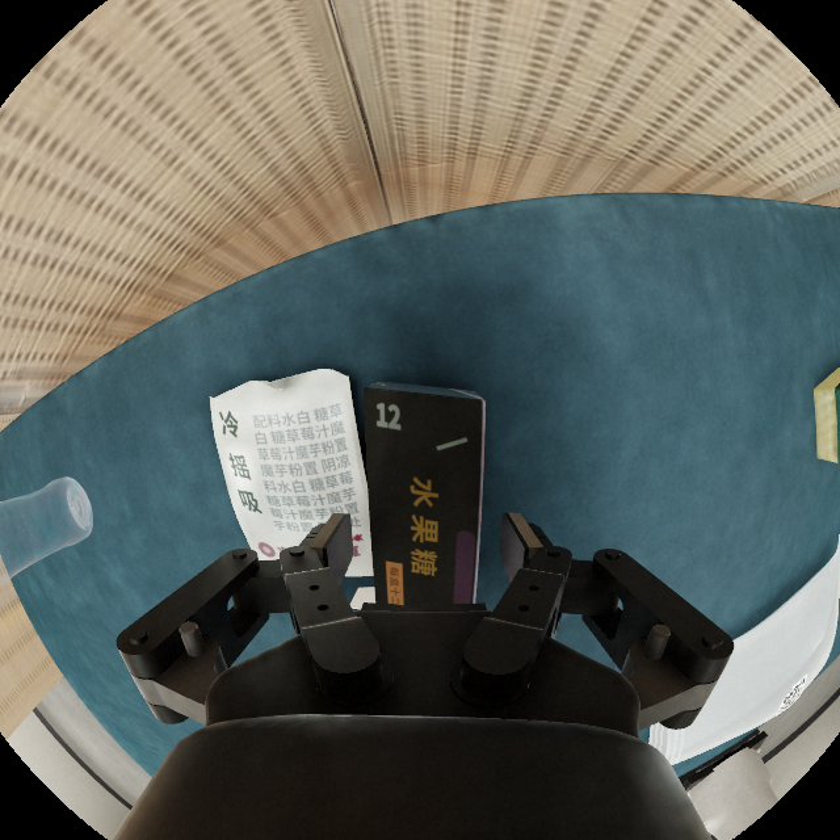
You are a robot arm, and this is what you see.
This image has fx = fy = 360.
Determine the axial distance between the fingertips and point <142, 561>.
=> 4.6 cm
Which of the two, point <769, 427> or point <536, 352>, is closer to the fingers of the gripper?
=> point <536, 352>
The gripper needs to line up with point <142, 561>; what side-to-side move does that take?
=> left: 22.0 cm
